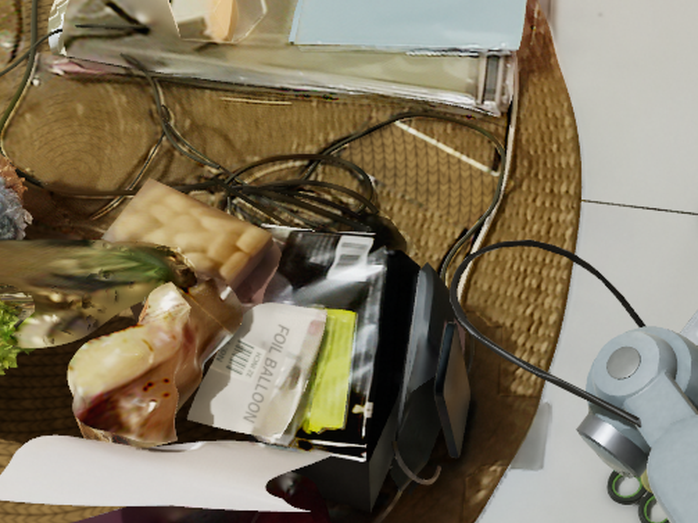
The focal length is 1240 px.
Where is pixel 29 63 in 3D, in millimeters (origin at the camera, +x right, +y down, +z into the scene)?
(-416, -259, 1636)

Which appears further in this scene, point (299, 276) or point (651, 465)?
point (299, 276)

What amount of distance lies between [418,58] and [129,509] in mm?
696

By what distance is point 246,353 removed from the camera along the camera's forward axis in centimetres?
120.5

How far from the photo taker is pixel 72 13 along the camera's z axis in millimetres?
1650

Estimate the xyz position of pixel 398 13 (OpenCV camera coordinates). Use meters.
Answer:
(0.064, -0.319, 1.599)

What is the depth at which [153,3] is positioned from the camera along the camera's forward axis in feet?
5.414

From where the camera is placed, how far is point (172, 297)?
1155 mm

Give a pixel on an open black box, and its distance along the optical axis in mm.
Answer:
(340, 325), 1237 mm

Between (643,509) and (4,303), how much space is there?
679 mm

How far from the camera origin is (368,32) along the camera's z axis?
1586 millimetres

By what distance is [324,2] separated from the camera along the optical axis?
161.8cm

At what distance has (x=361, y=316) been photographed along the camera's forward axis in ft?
4.080

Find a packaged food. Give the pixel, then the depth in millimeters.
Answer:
[117, 375], 1123 millimeters

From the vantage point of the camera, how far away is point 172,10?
1578 millimetres

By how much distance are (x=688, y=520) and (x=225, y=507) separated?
0.373m

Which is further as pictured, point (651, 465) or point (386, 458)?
point (386, 458)

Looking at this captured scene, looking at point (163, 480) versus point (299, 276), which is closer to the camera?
point (163, 480)

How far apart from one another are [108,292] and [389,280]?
28.6 centimetres
